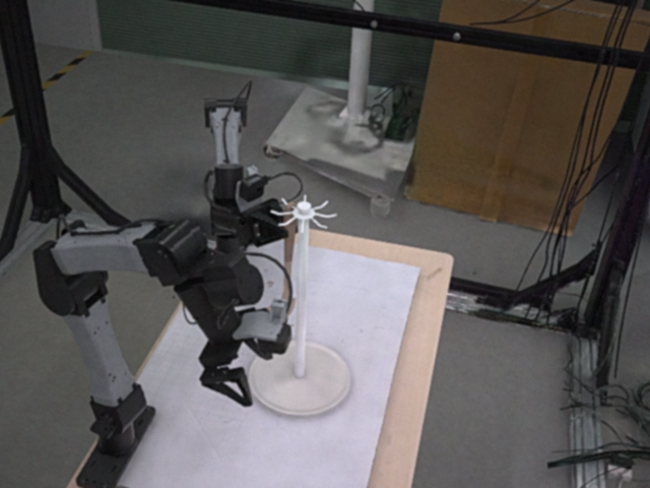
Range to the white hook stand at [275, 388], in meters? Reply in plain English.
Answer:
The z-distance from the camera to the white hook stand at [275, 388] is 1.61 m.
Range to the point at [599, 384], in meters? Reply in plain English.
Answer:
The z-distance from the camera to the point at [599, 384] is 2.50 m.
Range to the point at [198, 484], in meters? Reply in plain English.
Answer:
The z-distance from the camera to the point at [198, 484] is 1.44 m.
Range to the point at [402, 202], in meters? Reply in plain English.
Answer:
The z-distance from the camera to the point at [402, 202] is 3.41 m.
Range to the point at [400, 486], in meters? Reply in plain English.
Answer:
The z-distance from the camera to the point at [400, 486] is 1.47 m.
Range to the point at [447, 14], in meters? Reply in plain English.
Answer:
The z-distance from the camera to the point at [447, 14] is 3.02 m.
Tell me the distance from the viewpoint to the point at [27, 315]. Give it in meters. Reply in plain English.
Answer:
As far as I can tell, the point at [27, 315] is 2.72 m from the camera.
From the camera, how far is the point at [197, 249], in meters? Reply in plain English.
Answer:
The image puts the point at [197, 249] at a depth of 1.13 m.
